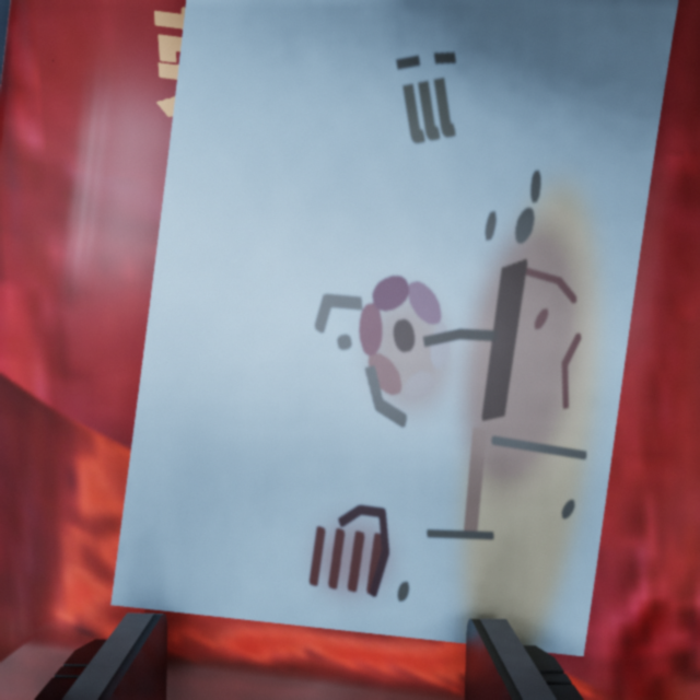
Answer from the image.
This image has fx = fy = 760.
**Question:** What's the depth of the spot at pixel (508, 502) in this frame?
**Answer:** 14.8 centimetres

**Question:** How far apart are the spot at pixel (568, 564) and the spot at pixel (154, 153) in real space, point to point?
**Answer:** 11.3 centimetres

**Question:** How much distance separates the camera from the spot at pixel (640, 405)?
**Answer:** 14.9 centimetres

